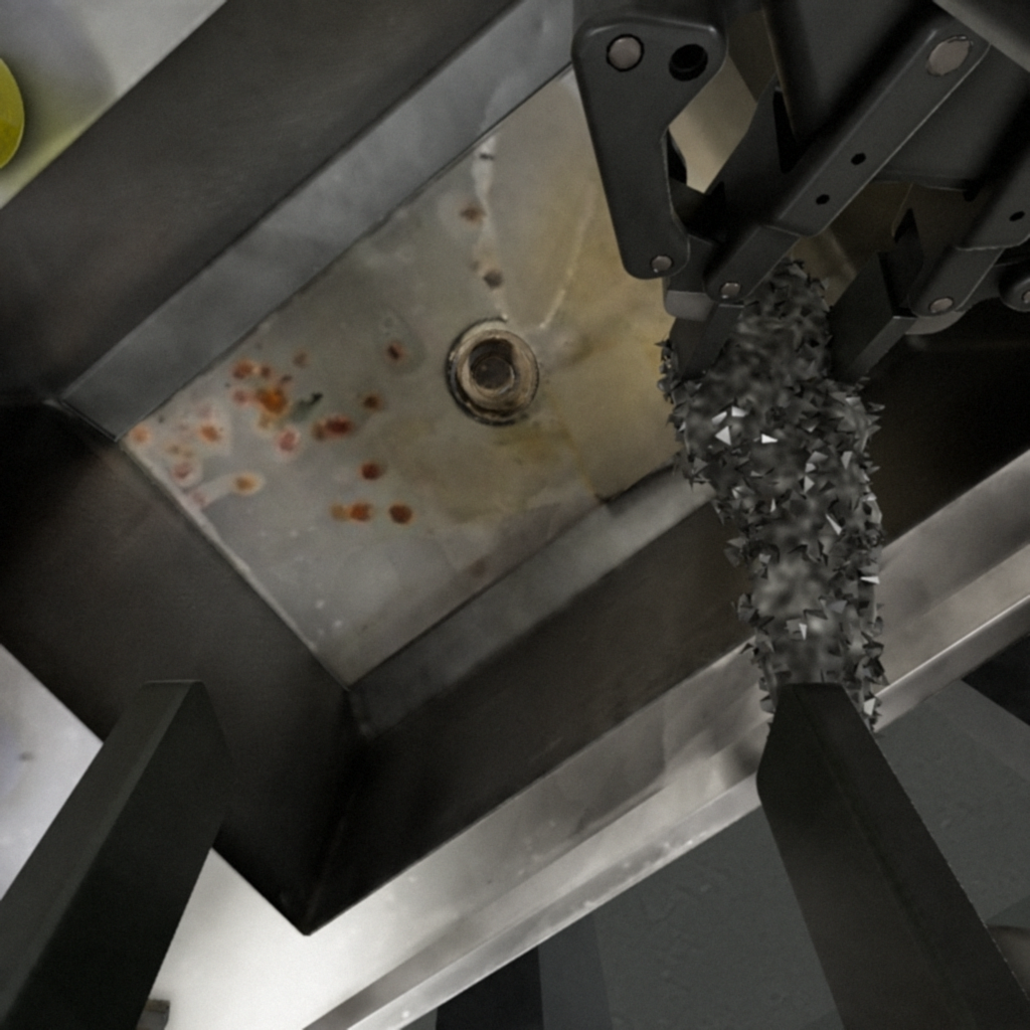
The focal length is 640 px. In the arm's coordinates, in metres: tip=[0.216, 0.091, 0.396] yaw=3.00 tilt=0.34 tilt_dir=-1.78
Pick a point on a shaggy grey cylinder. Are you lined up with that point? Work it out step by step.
Shaggy grey cylinder: at (803, 476)
Spot straight below the gripper: (498, 420)
Offset right in the picture ≈ 0.078 m
Offset up in the picture ≈ 0.018 m, after correcting for the viewing angle (in raw pixels, the point is below the landing spot)
Picture right, in the arm's axes = (cos(yaw), sin(yaw)) = (cos(3.00), sin(3.00)) = (-0.990, 0.141)
Picture up, in the arm's axes = (-sin(yaw), cos(yaw)) = (-0.141, -0.990)
Move = offset right × picture right + offset up × picture up = 0.078 × (-0.990, 0.141) + 0.018 × (-0.141, -0.990) = (-0.080, -0.007) m
New position = tip + move = (0.216, 0.091) + (-0.080, -0.007) = (0.136, 0.084) m
Distance to move = √((-0.080)² + (-0.007)²) = 0.080 m
Lined up (within 0.02 m)? 0.080 ≥ 0.02, so no
